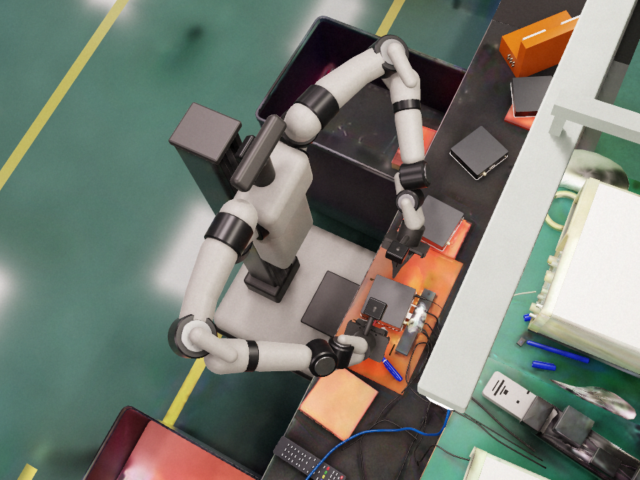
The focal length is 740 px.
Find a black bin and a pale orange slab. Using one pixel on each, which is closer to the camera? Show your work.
Black bin: at (134, 424), depth: about 224.6 cm
Pale orange slab: at (348, 407), depth: about 172.5 cm
Comparison: 172.5 < 224.6
Answer: pale orange slab
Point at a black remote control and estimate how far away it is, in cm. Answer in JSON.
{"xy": [299, 456], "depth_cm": 169.7}
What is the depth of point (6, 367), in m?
2.754
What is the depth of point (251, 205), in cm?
154.1
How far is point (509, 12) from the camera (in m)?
2.101
